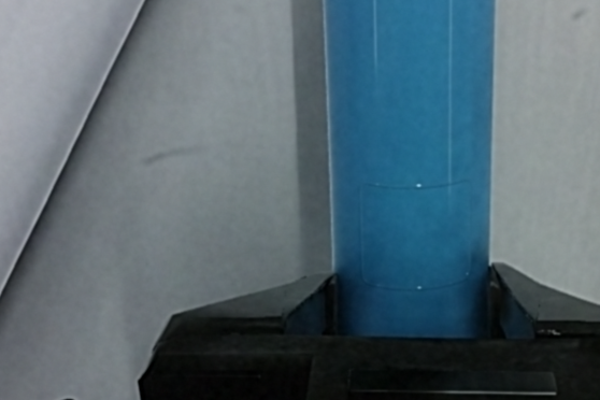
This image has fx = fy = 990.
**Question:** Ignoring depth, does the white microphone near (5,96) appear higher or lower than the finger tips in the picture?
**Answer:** In the picture, the white microphone near (5,96) appears higher than the finger tips.

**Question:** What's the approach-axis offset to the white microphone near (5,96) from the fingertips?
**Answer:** Still 2cm.

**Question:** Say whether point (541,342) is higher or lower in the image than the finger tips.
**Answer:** Point (541,342) is lower in the image.

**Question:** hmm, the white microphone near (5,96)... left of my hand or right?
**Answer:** I'm going with left.

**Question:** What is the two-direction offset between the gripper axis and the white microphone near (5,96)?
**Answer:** It's 9cm to the left and 4cm up.

